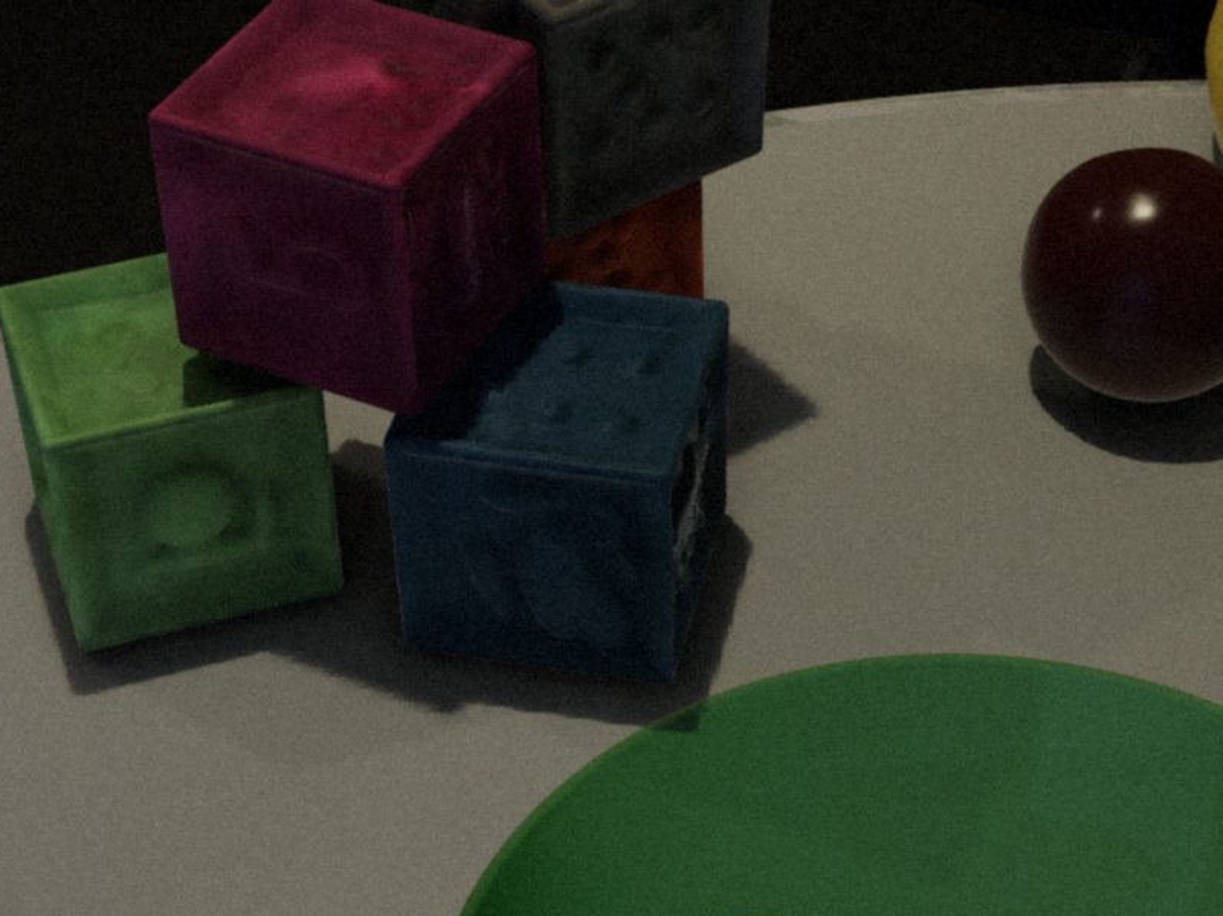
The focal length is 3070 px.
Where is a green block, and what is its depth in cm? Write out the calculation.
Location: (104, 387)
Edges: (140, 258), (215, 621)
Span in the image = √((215 - 140)² + (621 - 258)²) = 371 px
Real span ≈ 7.5 cm
Depth = focal length × real span / span in the image = 3070 × 7.5 / 371 = 62.1 cm
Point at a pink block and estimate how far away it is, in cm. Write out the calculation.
Location: (307, 133)
Edges: (161, 217), (541, 200)
Span in the image = √((541 - 161)² + (217 - 200)²) = 380 px
Real span ≈ 7.4 cm
Depth = focal length × real span / span in the image = 3070 × 7.4 / 380 = 59.8 cm
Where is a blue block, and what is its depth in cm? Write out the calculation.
Location: (603, 483)
Edges: (530, 665), (578, 284)
Span in the image = √((578 - 530)² + (665 - 284)²) = 384 px
Real span ≈ 7.5 cm
Depth = focal length × real span / span in the image = 3070 × 7.5 / 384 = 60.0 cm
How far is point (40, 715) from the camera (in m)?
0.599
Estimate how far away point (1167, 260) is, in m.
0.617
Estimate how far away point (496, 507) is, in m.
0.579
